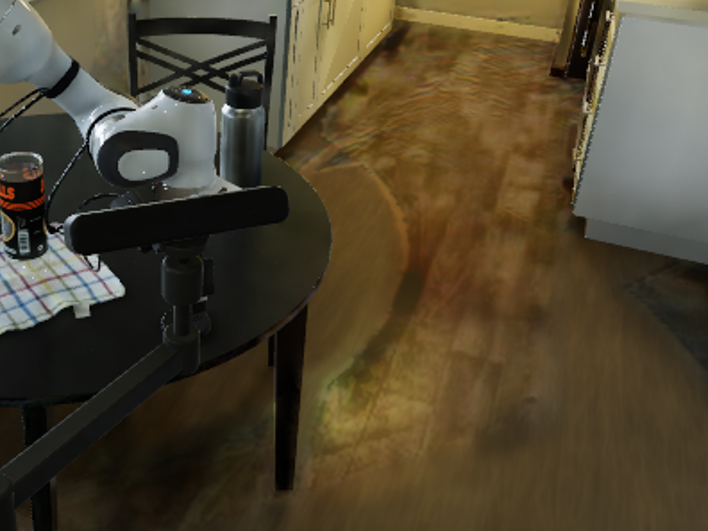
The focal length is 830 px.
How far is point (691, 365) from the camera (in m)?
2.509
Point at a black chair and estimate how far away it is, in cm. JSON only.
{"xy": [263, 29], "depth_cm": 250.5}
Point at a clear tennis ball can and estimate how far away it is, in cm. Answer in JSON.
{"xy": [22, 254], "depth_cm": 138.3}
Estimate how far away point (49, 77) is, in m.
1.144
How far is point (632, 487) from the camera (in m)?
2.066
